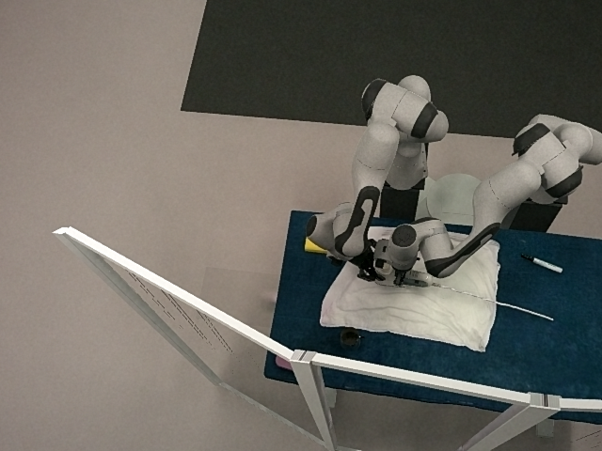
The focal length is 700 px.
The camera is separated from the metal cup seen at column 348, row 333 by 2.4 m.
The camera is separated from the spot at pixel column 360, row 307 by 2.4 m.
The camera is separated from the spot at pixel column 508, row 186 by 1.9 m.
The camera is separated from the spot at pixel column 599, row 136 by 2.1 m.
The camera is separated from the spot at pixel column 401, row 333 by 2.4 m.
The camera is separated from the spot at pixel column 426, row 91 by 2.0 m.
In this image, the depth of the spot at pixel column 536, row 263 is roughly 2.4 m.
